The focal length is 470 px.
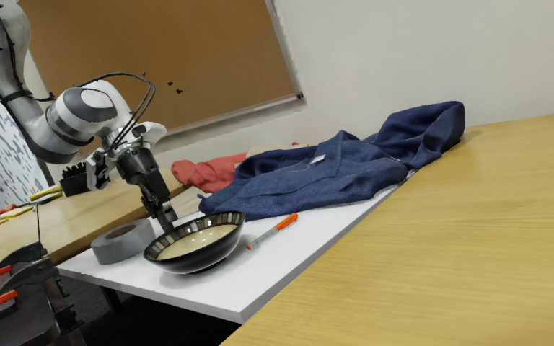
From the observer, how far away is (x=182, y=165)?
156.4cm

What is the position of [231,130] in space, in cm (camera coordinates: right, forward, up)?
(-17.3, 181.8, 16.2)

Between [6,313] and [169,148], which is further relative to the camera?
[169,148]

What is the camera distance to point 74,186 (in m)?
2.16

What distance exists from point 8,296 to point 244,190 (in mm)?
538

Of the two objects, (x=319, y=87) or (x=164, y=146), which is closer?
(x=319, y=87)

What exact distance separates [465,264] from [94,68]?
2061 mm

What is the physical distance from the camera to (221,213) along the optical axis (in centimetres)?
97.4

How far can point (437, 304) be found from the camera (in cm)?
52.9

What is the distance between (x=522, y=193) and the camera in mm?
730

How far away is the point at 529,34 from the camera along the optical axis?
104.2cm

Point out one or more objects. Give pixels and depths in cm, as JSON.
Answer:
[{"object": "grey tape roll", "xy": [125, 243], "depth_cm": 107.3}, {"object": "navy blue sweater", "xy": [349, 170], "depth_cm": 100.3}, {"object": "black pen caddy", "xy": [78, 183], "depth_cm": 214.2}, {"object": "bowl", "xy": [191, 245], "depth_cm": 96.3}]

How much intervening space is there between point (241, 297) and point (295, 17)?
0.98 meters

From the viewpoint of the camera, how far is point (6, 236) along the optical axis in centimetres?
171.8

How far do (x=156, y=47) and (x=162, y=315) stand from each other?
1334mm

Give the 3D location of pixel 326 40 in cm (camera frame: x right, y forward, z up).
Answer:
(14.5, 138.7, 38.9)

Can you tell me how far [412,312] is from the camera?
0.53 metres

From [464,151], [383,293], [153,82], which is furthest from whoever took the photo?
[153,82]
